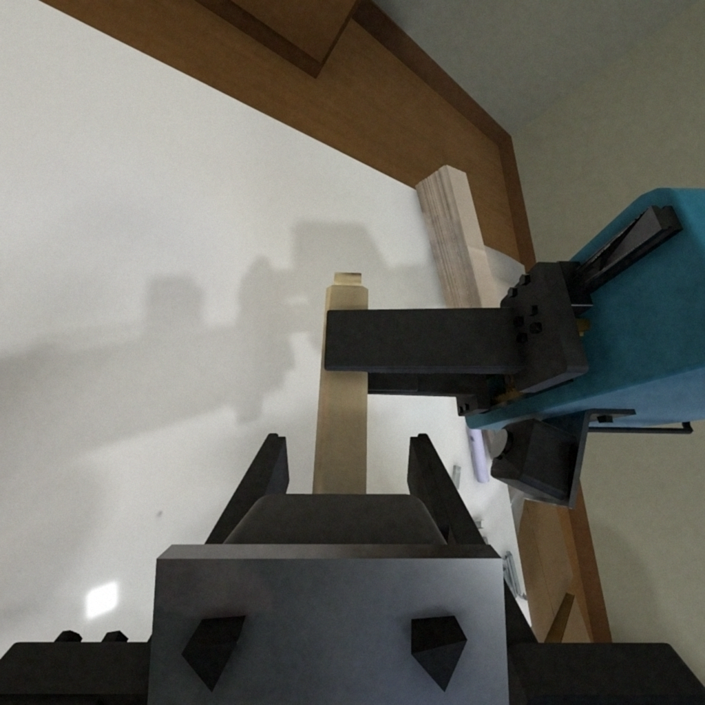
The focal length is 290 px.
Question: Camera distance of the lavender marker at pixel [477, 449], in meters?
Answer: Its depth is about 0.364 m.

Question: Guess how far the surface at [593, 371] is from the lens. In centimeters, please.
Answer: About 9.0 cm.

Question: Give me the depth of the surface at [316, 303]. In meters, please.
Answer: Roughly 0.267 m from the viewpoint.

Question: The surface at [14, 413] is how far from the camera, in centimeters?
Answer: Roughly 14.6 cm.

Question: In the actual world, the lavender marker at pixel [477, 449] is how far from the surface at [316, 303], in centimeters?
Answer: About 26.9 cm, straight-line.

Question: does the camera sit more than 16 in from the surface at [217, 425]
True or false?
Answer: False.

